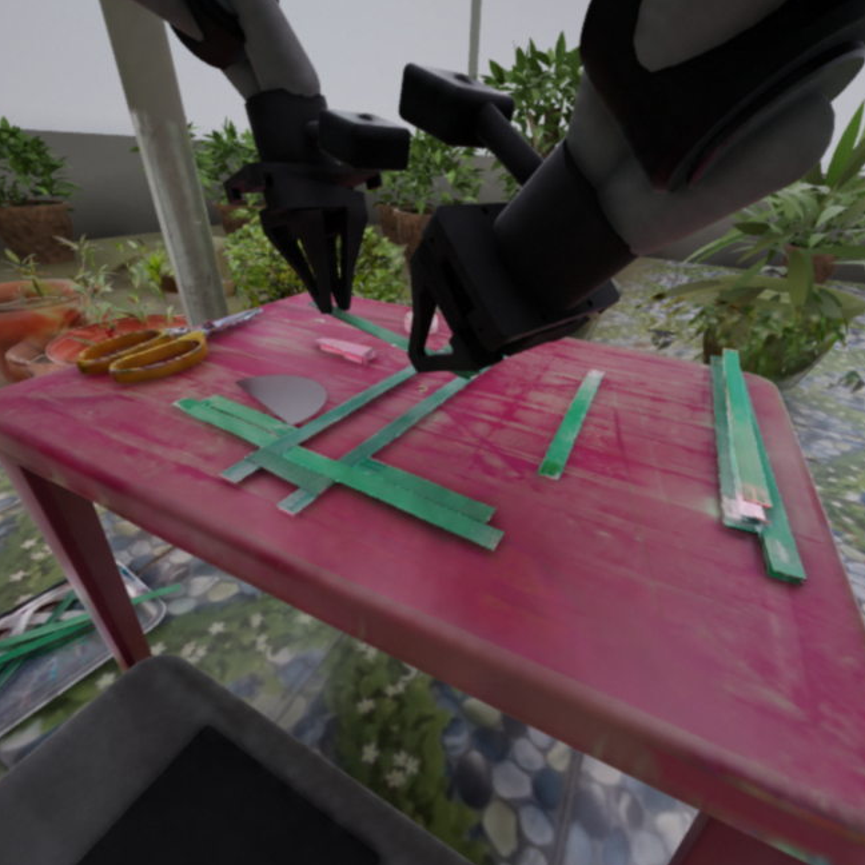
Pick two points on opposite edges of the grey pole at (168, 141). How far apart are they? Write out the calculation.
True size ≈ 8.7 cm
Edge pixels: (140, 149), (189, 136)
Size in the image = √((189 − 140)² + (149 − 136)²) = 51 px
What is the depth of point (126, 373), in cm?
37.4
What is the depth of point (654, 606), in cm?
21.2
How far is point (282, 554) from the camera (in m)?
0.228
